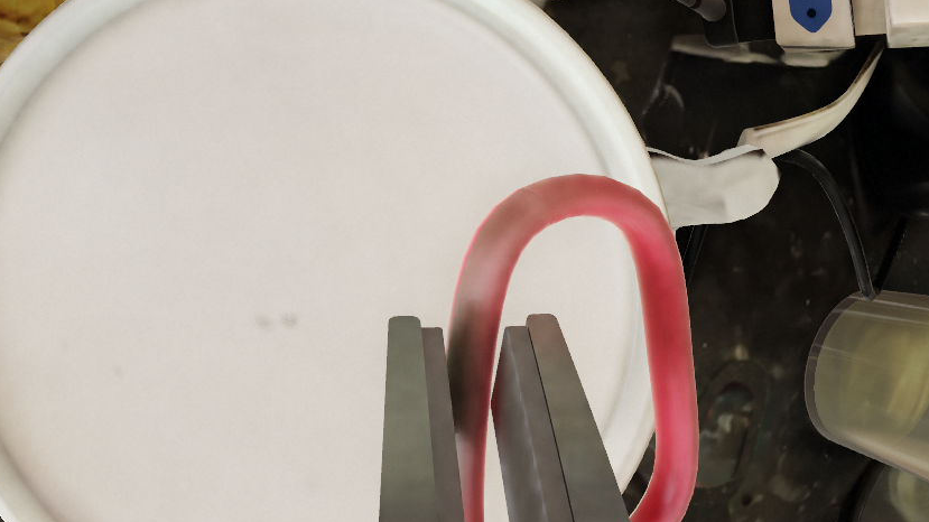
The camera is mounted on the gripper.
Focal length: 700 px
### How far should I advance the hand so its fingertips are level with the white plastic bag at (705,185), in inches?
4.9 inches

### The corked glass bottle: nearer than 5 inches to the end effector's fingertips? (Y/N)
N

### Does the white plastic bag at (705,185) sit on the left-hand side of the gripper in this picture? (Y/N)
N

